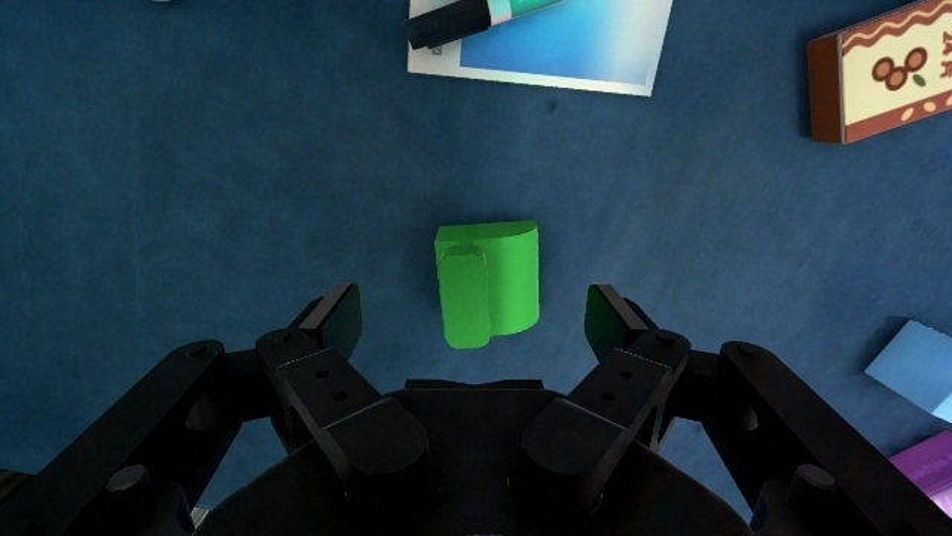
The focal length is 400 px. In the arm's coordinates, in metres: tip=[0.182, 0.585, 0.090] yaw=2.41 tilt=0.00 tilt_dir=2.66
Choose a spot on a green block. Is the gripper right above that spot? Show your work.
Green block: at (473, 305)
Going straight down, the gripper lands at: (473, 254)
Gap right in the picture ≈ 0.000 m
Gap up in the picture ≈ -0.030 m
Picture right, in the arm's axes = (cos(yaw), sin(yaw)) = (cos(2.41), sin(2.41)) = (-0.744, 0.668)
Picture up, in the arm's axes = (-sin(yaw), cos(yaw)) = (-0.668, -0.744)
Move = gap right * picture right + gap up * picture up = 0.000 * (-0.744, 0.668) + (-0.030) * (-0.668, -0.744) = (0.020, 0.022) m
New position = tip + move = (0.182, 0.585) + (0.020, 0.022) = (0.202, 0.607) m
Distance to move = sqrt(0.020^2 + 0.022^2) = 0.030 m
Lined up (within 0.02 m)? 0.030 >= 0.02, so no
